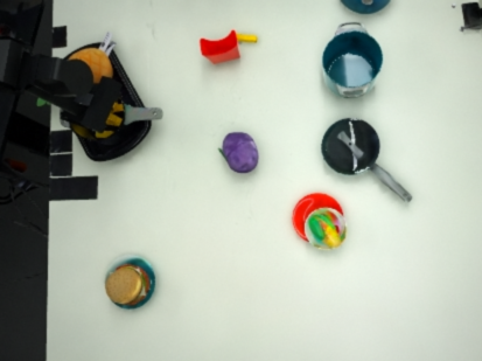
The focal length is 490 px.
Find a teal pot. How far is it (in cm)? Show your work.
Pixel: (353, 57)
Edges: (322, 60), (382, 60)
Size in pixels = 382 - 322 = 60 px
True size ≈ 11.7 cm
Depth = focal length · true size / size in pixels = 490 · 11.7 / 60 = 95.5 cm
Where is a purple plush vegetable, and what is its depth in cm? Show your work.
Pixel: (244, 155)
Edges: (228, 133), (252, 170)
Size in pixels = √((252 - 228)² + (170 - 133)²) = 44 px
True size ≈ 8.5 cm
Depth = focal length · true size / size in pixels = 490 · 8.5 / 44 = 94.7 cm
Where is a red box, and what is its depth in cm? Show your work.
Pixel: (222, 49)
Edges: (202, 52), (238, 43)
Size in pixels = √((238 - 202)² + (52 - 43)²) = 37 px
True size ≈ 7.9 cm
Depth = focal length · true size / size in pixels = 490 · 7.9 / 37 = 104.6 cm
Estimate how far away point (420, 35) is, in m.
1.005
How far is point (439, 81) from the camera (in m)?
0.988
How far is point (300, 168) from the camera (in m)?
0.993
